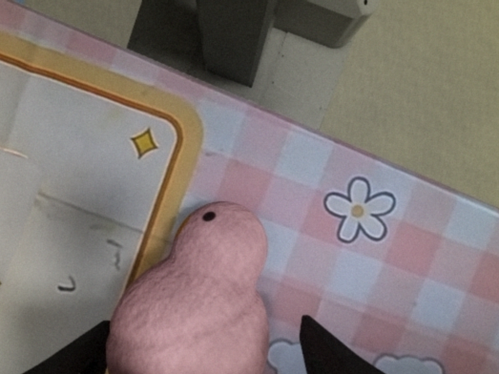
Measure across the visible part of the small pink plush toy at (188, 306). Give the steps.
True span ≈ 5.9 cm
Edge pixels: (116, 306), (265, 306)
Apparent span = 265 − 116 = 149 px
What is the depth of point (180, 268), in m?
0.099
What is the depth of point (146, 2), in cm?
58.0
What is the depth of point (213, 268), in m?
0.097
